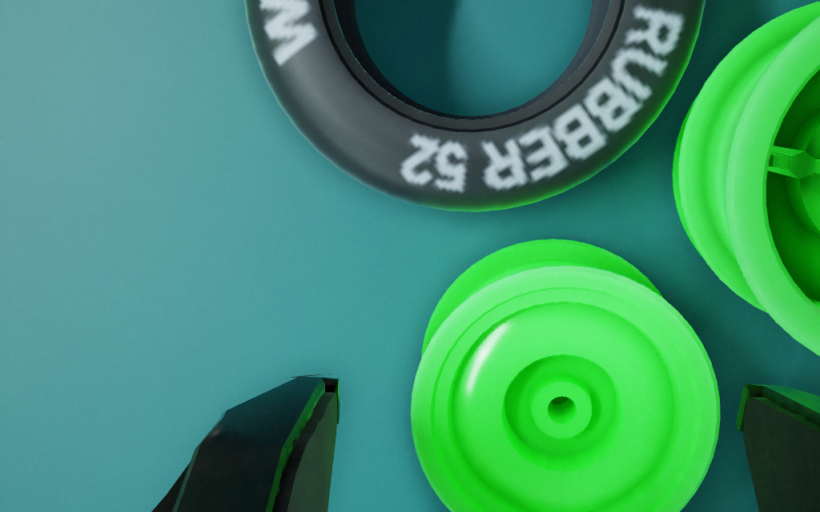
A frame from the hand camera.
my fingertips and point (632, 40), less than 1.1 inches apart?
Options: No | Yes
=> No
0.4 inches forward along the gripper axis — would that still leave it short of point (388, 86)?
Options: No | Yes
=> Yes
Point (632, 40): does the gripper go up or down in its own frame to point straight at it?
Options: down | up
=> up
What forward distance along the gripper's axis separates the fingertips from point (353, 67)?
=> 0.3 inches.
